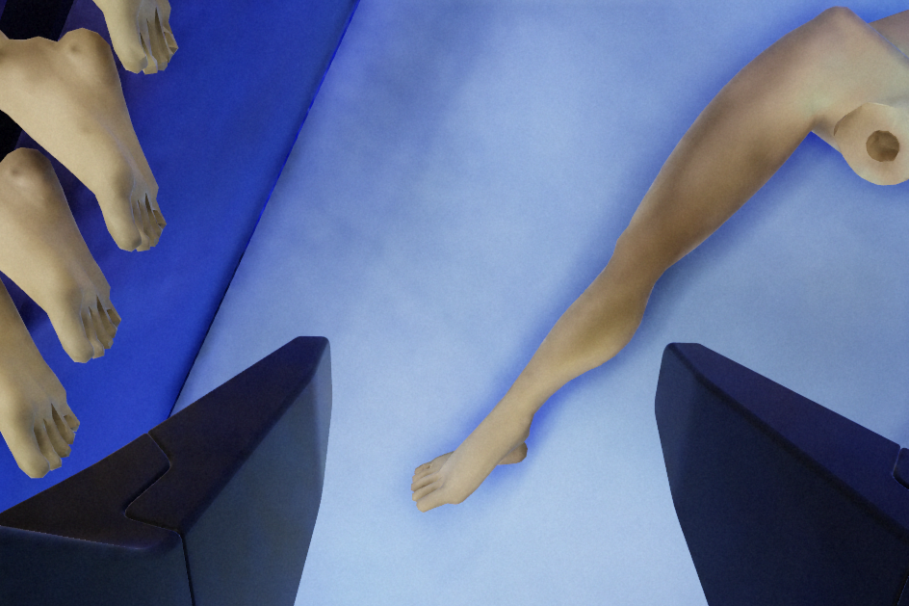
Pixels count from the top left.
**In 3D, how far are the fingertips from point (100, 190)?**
Approximately 3.1in

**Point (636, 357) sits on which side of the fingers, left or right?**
Right

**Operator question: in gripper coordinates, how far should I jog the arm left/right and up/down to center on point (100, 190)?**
2.6in left, 0.4in up

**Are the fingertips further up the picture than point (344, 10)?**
No

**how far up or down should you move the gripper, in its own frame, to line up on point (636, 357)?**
2.7in down

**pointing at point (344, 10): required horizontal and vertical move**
1.4in left, 1.0in up

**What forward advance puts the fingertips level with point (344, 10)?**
Approximately 7.0in

